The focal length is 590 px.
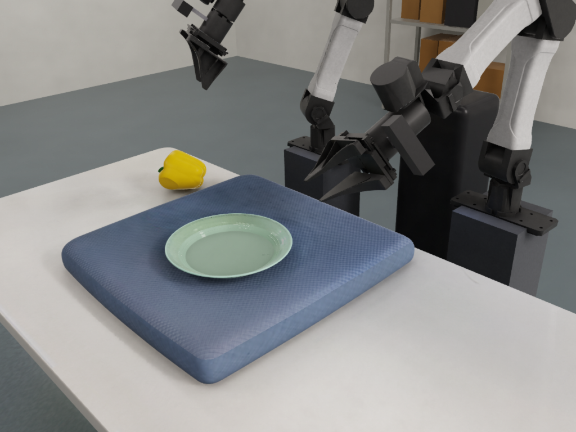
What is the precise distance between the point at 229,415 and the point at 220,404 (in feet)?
0.076

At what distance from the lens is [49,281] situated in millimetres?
976

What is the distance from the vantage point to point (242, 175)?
1.231 m

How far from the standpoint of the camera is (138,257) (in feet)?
3.084

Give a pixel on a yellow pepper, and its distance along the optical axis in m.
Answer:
[174, 175], 1.242 m

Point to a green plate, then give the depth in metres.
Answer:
(262, 239), 0.972 metres

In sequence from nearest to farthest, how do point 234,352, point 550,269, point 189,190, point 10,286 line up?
point 234,352, point 10,286, point 189,190, point 550,269

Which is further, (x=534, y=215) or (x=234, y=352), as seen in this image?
(x=534, y=215)

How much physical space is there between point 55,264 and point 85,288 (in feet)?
0.413

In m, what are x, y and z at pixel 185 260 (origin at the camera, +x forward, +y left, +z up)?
(0.916, 0.160, -0.070)

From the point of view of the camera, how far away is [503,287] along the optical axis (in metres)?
0.928

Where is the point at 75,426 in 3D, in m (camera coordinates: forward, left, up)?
(1.844, 0.668, -0.661)

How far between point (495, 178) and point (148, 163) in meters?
0.803

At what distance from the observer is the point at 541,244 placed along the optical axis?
1181 mm

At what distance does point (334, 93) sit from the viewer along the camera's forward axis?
55.41 inches

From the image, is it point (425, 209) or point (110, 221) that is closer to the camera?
point (110, 221)

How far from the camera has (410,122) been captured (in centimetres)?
89.6

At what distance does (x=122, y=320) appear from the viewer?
855 mm

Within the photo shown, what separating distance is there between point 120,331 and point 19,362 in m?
1.501
